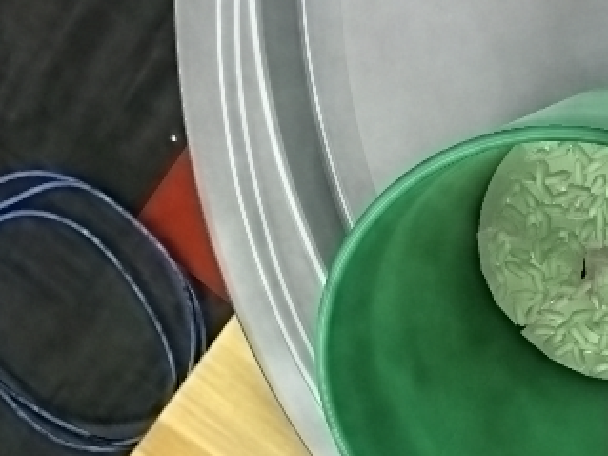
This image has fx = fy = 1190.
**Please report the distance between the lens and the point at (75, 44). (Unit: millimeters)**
1143mm.

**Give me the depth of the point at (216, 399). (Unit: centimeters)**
29.3cm.

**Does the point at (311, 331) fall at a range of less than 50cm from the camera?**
Yes.

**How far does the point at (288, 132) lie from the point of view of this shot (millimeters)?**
259mm.

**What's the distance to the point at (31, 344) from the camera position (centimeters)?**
125.6cm.

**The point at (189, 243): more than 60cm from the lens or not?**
Yes.

